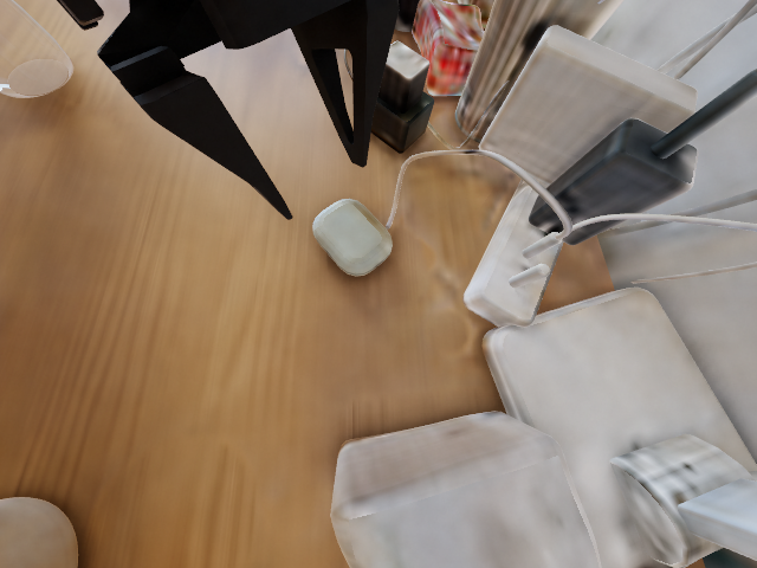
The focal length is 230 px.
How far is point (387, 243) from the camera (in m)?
0.162
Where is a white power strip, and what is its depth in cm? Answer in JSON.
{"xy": [496, 294], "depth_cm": 14.9}
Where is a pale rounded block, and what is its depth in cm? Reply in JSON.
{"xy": [351, 244], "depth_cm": 15.7}
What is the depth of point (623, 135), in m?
0.111
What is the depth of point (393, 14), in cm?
9.6
